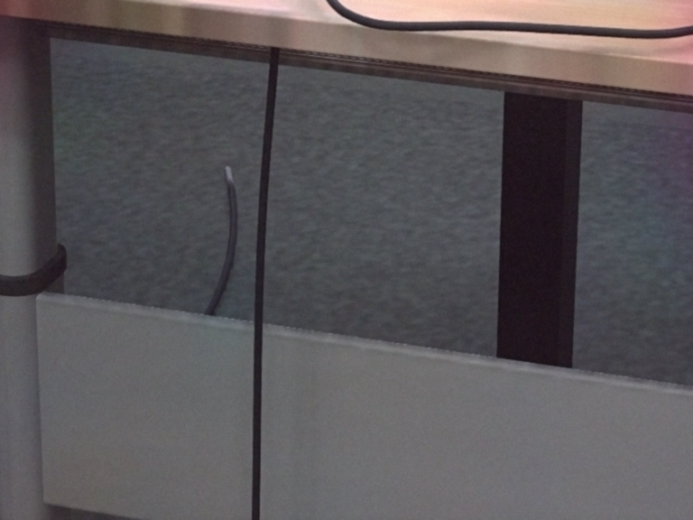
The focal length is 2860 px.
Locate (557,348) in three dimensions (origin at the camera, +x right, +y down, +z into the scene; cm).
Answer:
(17.3, 7.2, 234.8)

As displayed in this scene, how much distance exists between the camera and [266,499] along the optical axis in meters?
1.80

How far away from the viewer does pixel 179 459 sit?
181.3 cm

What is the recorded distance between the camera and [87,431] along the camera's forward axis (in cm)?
182.7

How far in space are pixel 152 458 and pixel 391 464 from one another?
0.16m

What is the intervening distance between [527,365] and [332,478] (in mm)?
155

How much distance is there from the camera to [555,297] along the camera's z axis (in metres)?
2.33

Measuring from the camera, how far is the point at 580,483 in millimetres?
1728

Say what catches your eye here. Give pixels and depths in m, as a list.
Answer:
- black lamp power cord [387, 27]: 1.451 m

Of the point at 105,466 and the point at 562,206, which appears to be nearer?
the point at 105,466

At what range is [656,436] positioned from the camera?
1699 mm

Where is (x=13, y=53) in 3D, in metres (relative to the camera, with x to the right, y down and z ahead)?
(-0.202, -0.125, 1.736)

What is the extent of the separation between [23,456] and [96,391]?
71 mm

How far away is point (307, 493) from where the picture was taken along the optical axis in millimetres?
1792

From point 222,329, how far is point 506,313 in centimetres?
62.0

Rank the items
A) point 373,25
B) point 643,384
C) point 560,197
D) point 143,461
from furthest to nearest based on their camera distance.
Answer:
point 560,197 > point 143,461 > point 643,384 > point 373,25

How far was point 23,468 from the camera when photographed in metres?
1.84

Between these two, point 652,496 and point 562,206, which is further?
point 562,206
